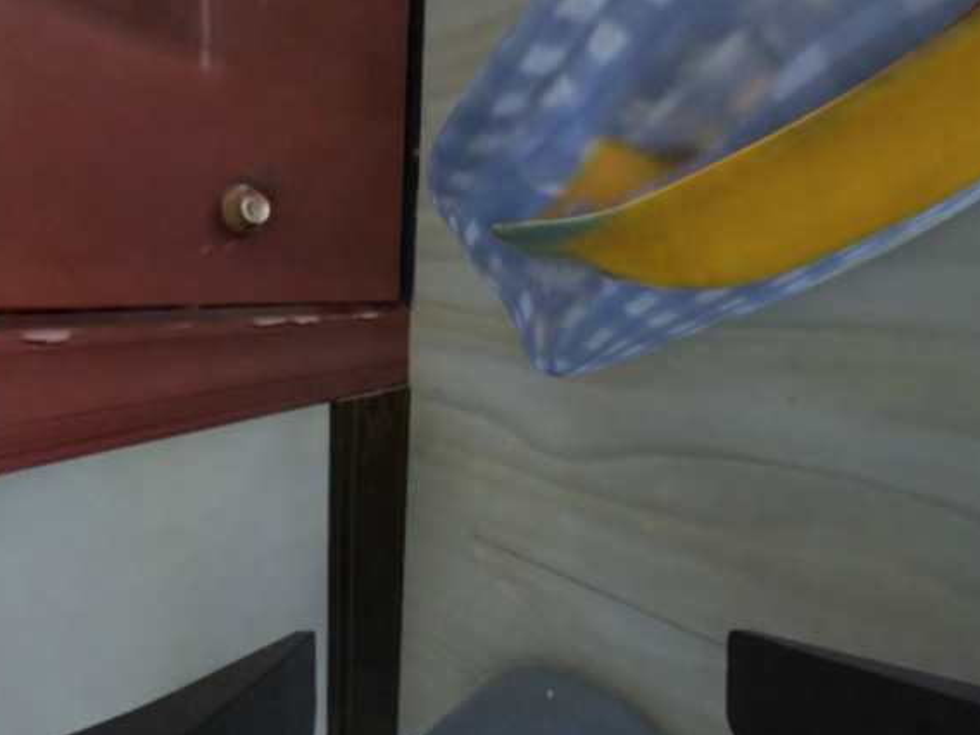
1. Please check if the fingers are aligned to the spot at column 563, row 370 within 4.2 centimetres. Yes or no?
No
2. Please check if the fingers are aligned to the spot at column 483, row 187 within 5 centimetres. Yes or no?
No
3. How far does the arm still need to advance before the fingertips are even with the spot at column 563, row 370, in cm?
13.0 centimetres
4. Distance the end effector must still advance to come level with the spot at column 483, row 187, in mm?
135 millimetres
